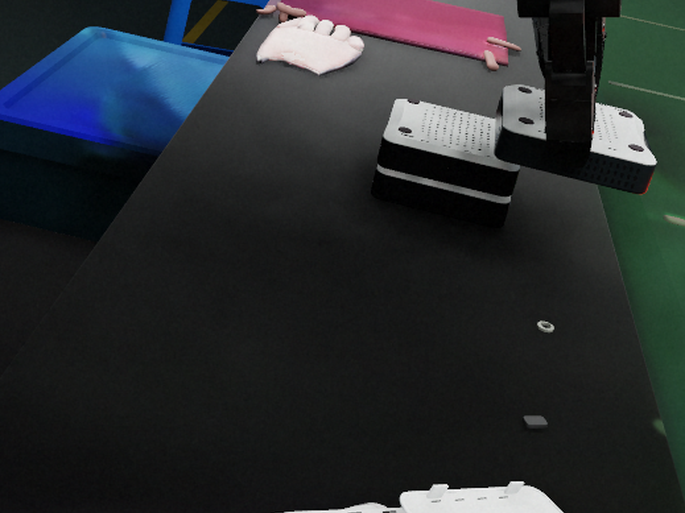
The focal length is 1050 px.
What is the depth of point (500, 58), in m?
1.183
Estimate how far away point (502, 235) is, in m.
0.770
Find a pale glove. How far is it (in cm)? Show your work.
Pixel: (300, 36)
Opposite edges: (267, 35), (360, 55)
Span in pixels = √((360 − 267)² + (55 − 35)²) = 95 px
Physical span ≈ 9.7 cm
Depth = focal length × physical span ÷ span in pixels = 1050 × 9.7 ÷ 95 = 107.2 cm
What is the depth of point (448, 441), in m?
0.535
